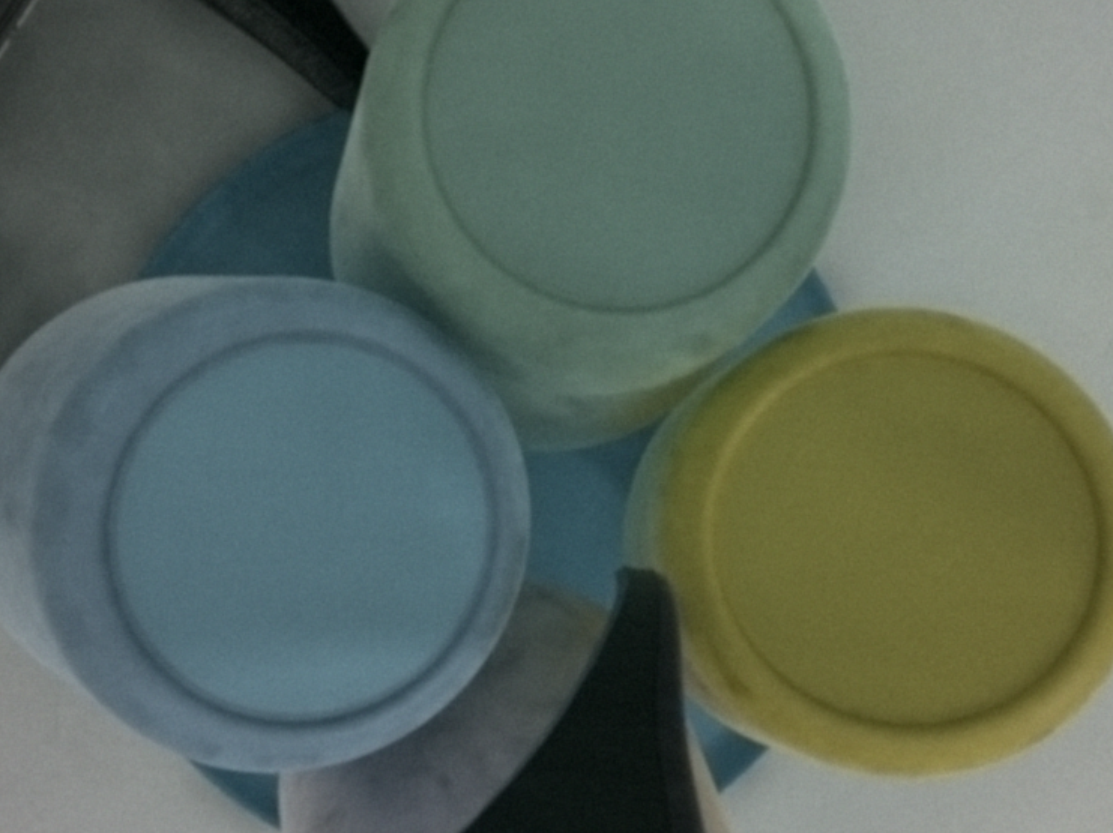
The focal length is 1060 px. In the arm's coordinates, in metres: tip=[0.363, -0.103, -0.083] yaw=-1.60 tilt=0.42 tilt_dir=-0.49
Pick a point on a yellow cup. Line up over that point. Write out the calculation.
Yellow cup: at (816, 530)
Where the gripper would land: (976, 618)
Offset right in the image ~ -0.017 m
Offset up in the image ~ 0.009 m
Image right, in the arm's axes = (cos(yaw), sin(yaw)) = (cos(-1.60), sin(-1.60)) = (-0.029, -1.000)
Image up, in the arm's axes = (-sin(yaw), cos(yaw)) = (1.000, -0.029)
Move = offset right * image right + offset up * image up = -0.017 * (-0.029, -1.000) + 0.009 * (1.000, -0.029) = (0.009, 0.017) m
New position = tip + move = (0.363, -0.103) + (0.009, 0.017) = (0.372, -0.086) m
Distance to move = sqrt(0.009**2 + 0.017**2) = 0.019 m
Lined up before the move (within 0.02 m)? 0.019 < 0.02, so yes
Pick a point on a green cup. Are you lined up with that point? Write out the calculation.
Green cup: at (547, 107)
Where the gripper would land: (976, 618)
Offset right in the image ~ -0.051 m
Offset up in the image ~ 0.058 m
Image right, in the arm's axes = (cos(yaw), sin(yaw)) = (cos(-1.60), sin(-1.60)) = (-0.029, -1.000)
Image up, in the arm's axes = (-sin(yaw), cos(yaw)) = (1.000, -0.029)
Move = offset right * image right + offset up * image up = -0.051 * (-0.029, -1.000) + 0.058 * (1.000, -0.029) = (0.059, 0.049) m
New position = tip + move = (0.363, -0.103) + (0.059, 0.049) = (0.422, -0.054) m
Distance to move = sqrt(0.059**2 + 0.049**2) = 0.077 m
Lined up (within 0.02 m)? 0.077 >= 0.02, so no
